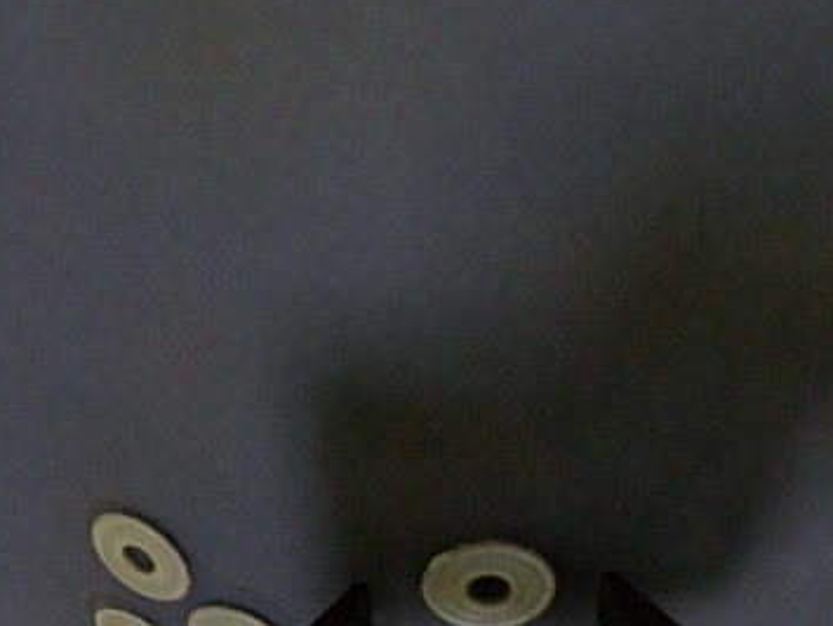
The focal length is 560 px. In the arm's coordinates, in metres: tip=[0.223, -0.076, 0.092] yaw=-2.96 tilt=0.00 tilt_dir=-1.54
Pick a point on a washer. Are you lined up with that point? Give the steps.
Washer: pixel (457, 563)
Where the gripper would land: (484, 577)
Offset right in the picture: about -0.007 m
Offset up in the picture: about 0.008 m
Picture right, in the arm's axes = (cos(yaw), sin(yaw)) = (cos(-2.96), sin(-2.96)) = (-0.984, -0.181)
Picture up, in the arm's axes = (-sin(yaw), cos(yaw)) = (0.181, -0.984)
Move = offset right * picture right + offset up * picture up = -0.007 * (-0.984, -0.181) + 0.008 * (0.181, -0.984) = (0.008, -0.007) m
Goal = tip + move = (0.223, -0.076) + (0.008, -0.007) = (0.231, -0.083) m
Distance to move = sqrt(0.008^2 + (-0.007)^2) = 0.011 m
Lined up (within 0.02 m)? 0.011 < 0.02, so yes
